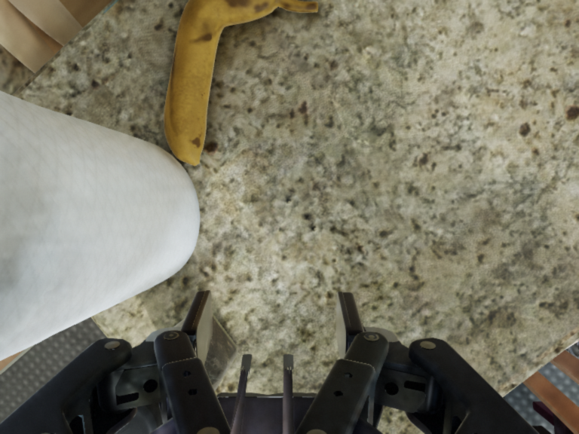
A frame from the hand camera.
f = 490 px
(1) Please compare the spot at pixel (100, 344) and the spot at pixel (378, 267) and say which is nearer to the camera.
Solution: the spot at pixel (100, 344)
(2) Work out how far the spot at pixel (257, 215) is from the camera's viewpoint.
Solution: about 437 mm
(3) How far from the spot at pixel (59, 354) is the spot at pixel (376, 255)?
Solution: about 1364 mm
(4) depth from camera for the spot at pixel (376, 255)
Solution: about 429 mm
